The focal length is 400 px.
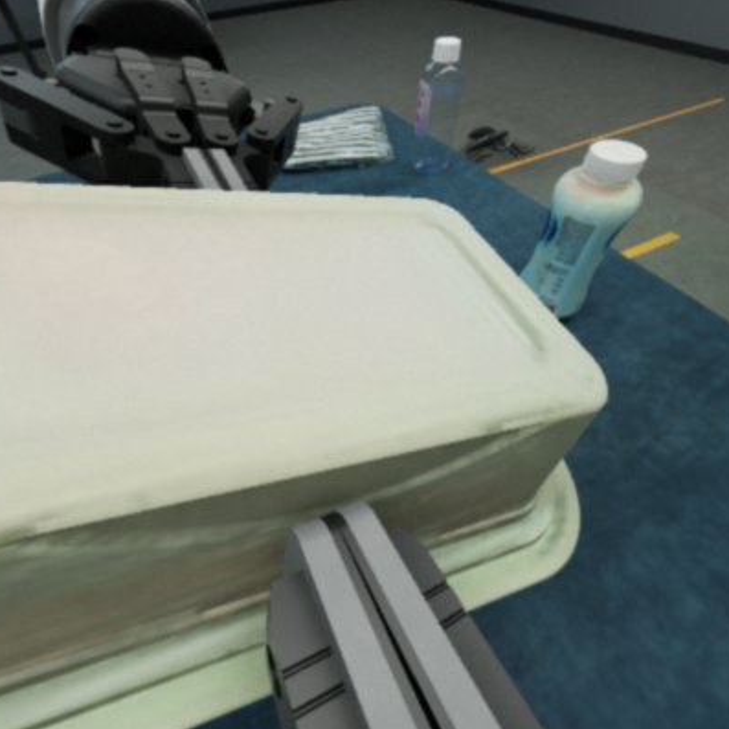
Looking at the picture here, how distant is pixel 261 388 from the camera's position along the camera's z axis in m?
0.07

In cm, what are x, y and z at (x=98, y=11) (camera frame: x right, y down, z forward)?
(-11.4, -15.2, 14.5)

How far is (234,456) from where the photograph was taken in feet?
0.20

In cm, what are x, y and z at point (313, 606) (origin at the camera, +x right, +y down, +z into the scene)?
(-0.8, 3.4, 6.3)

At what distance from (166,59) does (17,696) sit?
0.745ft

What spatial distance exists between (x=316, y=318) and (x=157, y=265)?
36 mm

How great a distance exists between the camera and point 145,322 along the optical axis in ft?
0.23

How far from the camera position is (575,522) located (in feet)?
0.41

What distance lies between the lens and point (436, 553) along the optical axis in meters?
0.10

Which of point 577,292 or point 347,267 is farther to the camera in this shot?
point 577,292

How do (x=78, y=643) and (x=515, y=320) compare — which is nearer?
(x=78, y=643)

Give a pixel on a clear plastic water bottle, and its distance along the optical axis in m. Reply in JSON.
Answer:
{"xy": [430, 142], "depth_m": 0.579}

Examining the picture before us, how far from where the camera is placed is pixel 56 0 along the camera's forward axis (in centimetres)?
16.5

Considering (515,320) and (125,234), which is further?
(515,320)

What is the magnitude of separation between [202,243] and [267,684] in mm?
91

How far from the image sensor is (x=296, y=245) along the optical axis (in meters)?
0.10

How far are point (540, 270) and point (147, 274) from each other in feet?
1.35

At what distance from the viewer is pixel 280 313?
83 millimetres
